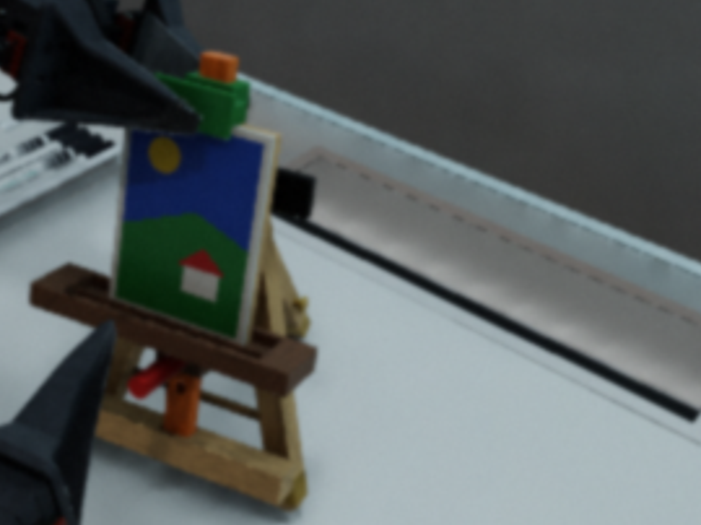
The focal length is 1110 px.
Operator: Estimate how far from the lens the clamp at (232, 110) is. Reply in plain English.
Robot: It's about 510 mm away.
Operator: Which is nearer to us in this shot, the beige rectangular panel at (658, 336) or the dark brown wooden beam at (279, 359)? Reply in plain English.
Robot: The dark brown wooden beam is nearer.
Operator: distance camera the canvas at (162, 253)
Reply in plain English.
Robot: That's 553 mm.
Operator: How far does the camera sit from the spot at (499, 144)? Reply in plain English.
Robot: Its depth is about 847 mm.
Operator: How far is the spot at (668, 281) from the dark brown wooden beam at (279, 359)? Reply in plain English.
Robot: Just about 376 mm.
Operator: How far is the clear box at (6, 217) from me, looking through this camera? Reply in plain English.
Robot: 805 mm or so.
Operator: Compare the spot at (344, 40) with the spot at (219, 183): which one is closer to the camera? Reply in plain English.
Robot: The spot at (219, 183) sits closer.
